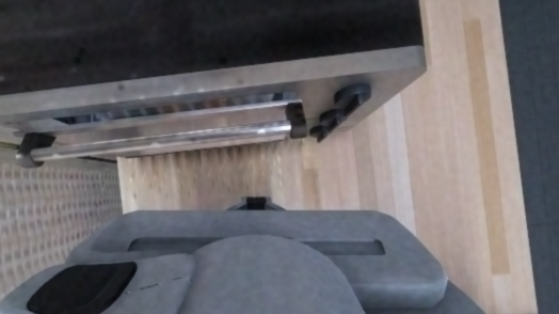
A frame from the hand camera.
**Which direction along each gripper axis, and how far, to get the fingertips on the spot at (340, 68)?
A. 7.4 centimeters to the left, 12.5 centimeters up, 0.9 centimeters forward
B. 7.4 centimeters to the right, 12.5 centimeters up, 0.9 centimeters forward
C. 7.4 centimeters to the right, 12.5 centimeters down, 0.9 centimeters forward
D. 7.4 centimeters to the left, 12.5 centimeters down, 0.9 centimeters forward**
B

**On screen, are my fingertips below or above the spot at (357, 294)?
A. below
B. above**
B

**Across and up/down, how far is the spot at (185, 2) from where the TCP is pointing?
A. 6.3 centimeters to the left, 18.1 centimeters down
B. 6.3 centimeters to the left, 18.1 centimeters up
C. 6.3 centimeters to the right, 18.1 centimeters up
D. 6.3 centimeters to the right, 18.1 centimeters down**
B

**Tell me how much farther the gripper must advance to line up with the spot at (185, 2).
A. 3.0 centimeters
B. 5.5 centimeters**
A

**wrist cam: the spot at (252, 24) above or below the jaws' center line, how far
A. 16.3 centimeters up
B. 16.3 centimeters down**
A

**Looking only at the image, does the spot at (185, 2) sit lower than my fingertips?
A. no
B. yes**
A

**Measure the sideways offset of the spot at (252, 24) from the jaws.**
0.4 centimeters to the left

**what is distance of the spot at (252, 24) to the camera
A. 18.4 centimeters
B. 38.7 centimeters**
A

